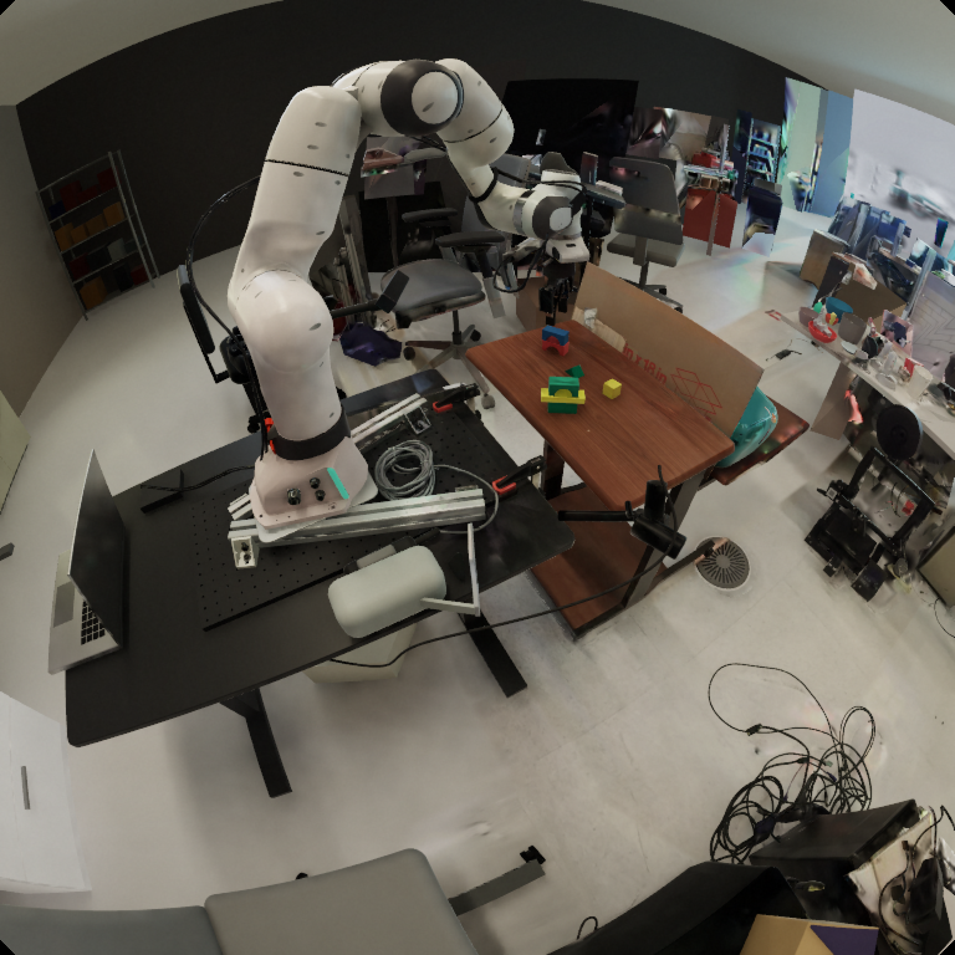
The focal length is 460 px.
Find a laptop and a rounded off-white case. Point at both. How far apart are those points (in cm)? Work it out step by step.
Laptop: pixel (96, 628), depth ~ 61.8 cm
Rounded off-white case: pixel (412, 588), depth ~ 62.2 cm
Difference across the image ~ 63.8 cm
Depth difference = 62.2 - 61.8 = 0.4 cm
Distance = sqrt(difference across the image**2 + depth difference**2) = sqrt(63.8**2 + 0.4**2) = 63.8 cm
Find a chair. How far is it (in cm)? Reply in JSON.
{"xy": [641, 192], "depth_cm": 209.9}
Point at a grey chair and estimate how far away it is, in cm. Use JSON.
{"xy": [449, 289], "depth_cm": 178.3}
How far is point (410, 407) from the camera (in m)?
0.933
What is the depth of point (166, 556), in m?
0.753
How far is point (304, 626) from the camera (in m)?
0.661
